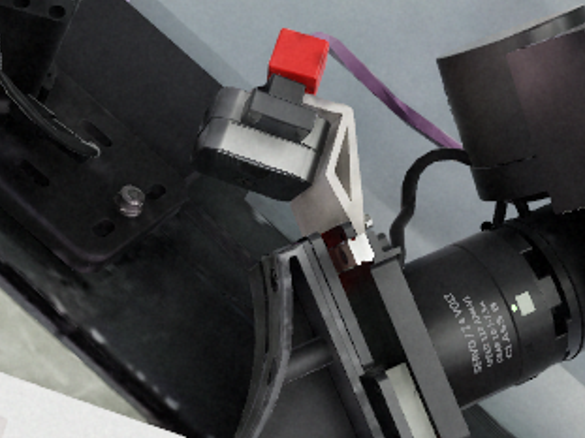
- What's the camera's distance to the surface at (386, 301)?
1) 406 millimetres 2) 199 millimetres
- 1
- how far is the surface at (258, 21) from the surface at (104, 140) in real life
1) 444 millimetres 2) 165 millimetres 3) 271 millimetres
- 2
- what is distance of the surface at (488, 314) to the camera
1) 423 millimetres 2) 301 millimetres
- 1
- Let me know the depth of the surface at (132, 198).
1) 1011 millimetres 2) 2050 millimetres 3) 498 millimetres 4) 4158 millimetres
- 3
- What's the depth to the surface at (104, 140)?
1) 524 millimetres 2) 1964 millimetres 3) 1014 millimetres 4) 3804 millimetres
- 1
